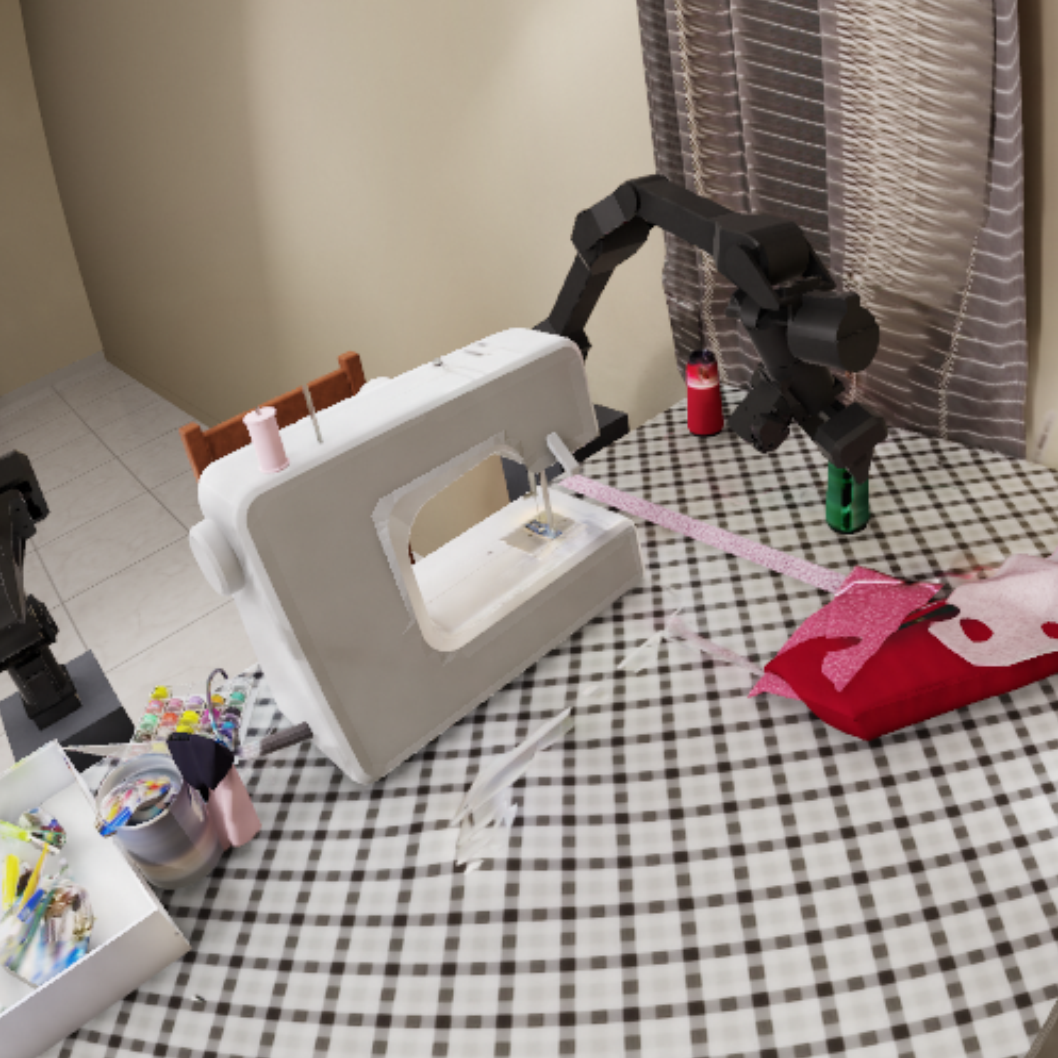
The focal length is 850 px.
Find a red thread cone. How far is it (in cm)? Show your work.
Pixel: (699, 386)
Edges: (705, 349), (705, 438)
Size in the image = 438 - 349 = 89 px
Real size ≈ 11.9 cm
Depth = focal length · real size / size in the image = 850 · 11.9 / 89 = 113.7 cm
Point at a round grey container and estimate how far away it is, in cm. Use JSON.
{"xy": [169, 824], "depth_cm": 53.6}
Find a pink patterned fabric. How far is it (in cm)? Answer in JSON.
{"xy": [875, 618], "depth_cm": 73.4}
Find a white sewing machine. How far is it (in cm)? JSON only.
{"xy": [407, 654], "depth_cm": 66.5}
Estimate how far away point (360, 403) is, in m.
0.668
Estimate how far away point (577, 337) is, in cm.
113.5
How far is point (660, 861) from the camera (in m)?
0.570
